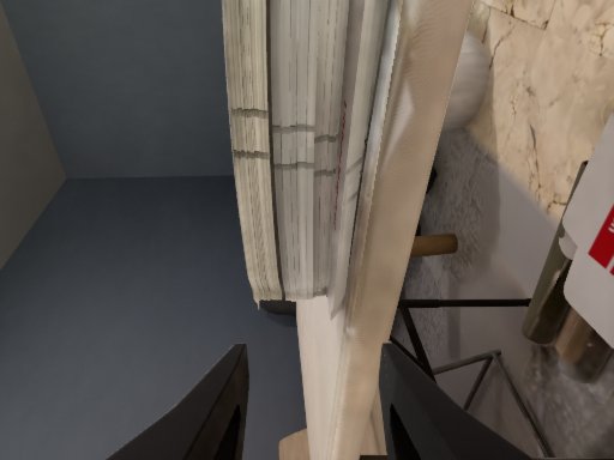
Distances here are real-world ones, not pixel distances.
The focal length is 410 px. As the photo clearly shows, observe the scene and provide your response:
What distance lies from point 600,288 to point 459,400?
1.699 meters

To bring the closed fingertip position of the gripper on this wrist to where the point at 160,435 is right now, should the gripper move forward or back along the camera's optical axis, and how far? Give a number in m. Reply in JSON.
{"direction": "back", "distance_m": 0.045}

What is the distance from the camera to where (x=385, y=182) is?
1.067ft

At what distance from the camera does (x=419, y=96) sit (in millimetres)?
283

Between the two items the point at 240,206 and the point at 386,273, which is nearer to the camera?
the point at 240,206

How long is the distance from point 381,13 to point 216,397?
0.261m

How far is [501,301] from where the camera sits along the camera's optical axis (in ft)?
4.102

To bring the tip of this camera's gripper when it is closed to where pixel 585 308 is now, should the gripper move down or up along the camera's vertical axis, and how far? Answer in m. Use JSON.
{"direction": "down", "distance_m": 0.032}

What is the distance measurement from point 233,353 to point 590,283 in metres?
0.354

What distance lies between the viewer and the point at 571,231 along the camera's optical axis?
1.174ft

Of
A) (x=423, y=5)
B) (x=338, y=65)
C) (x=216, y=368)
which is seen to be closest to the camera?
(x=216, y=368)

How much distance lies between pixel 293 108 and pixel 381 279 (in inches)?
7.08

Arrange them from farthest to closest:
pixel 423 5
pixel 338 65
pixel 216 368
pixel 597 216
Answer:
pixel 597 216
pixel 338 65
pixel 423 5
pixel 216 368

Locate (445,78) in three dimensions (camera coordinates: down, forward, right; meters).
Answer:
(-0.102, 0.277, 0.093)

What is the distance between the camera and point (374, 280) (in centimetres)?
39.3

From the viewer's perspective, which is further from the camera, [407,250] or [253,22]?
[407,250]

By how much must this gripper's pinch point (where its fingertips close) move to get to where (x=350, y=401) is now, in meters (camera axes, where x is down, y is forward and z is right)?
(0.185, 0.419, 0.054)

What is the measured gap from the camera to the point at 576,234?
0.353 m

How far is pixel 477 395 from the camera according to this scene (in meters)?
1.656

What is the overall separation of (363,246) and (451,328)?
5.521 ft

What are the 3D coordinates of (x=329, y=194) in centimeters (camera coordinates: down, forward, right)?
(-3.2, 37.5, 2.0)

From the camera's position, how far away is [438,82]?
0.912 feet

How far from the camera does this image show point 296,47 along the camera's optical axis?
0.290m

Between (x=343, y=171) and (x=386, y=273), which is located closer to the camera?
(x=343, y=171)

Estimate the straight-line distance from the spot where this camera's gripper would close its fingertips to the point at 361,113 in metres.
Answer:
0.226

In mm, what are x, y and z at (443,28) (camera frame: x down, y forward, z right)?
(-126, 257, 85)

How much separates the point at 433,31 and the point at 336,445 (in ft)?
1.837
